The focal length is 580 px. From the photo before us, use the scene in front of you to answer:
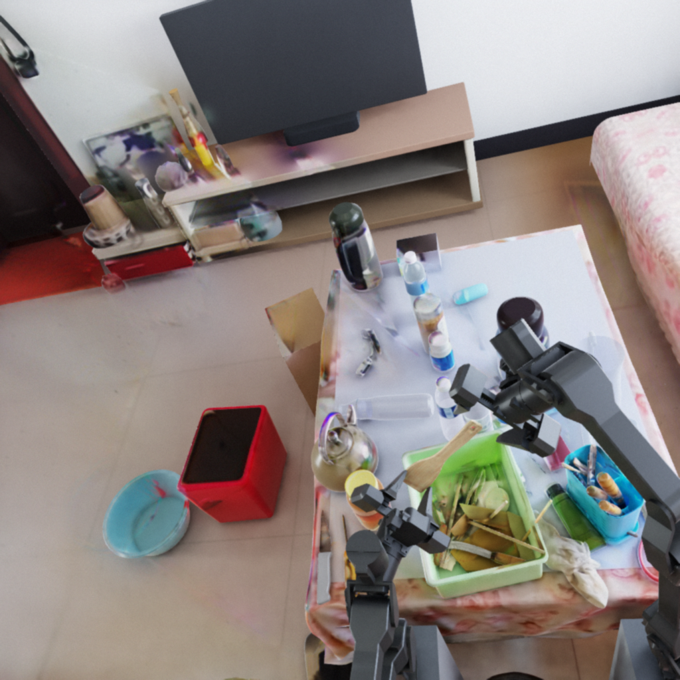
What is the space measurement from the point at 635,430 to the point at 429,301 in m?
0.851

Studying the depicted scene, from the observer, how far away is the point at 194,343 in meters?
2.697

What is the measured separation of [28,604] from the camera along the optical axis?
2.013 meters

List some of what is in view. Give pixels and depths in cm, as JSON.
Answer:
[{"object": "light blue basin", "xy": [127, 532], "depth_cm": 206.8}, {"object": "vacuum jug", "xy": [355, 261], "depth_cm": 180.9}, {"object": "red box", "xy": [244, 458], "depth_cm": 182.0}, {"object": "white pill jar", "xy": [444, 349], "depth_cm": 153.4}, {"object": "light wooden spatula", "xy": [425, 471], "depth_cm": 107.2}]

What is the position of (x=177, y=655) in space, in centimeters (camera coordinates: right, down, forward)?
(-48.8, 94.7, 175.2)

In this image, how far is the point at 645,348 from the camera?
2012 mm

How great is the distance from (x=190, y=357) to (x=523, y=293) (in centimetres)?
154.4

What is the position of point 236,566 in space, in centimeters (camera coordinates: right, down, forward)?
(-33.5, 73.4, 189.2)

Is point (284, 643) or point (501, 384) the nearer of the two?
point (501, 384)

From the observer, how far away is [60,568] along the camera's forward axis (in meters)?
2.075

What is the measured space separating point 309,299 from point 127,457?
99.1 cm

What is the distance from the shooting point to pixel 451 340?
1666mm

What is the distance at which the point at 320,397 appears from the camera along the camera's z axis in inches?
65.53

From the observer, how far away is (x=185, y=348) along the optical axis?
2.689 meters

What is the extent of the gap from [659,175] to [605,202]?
0.627 m

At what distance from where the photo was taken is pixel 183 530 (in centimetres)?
200.6

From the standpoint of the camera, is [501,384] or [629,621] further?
[629,621]

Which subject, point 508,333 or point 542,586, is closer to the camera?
point 508,333
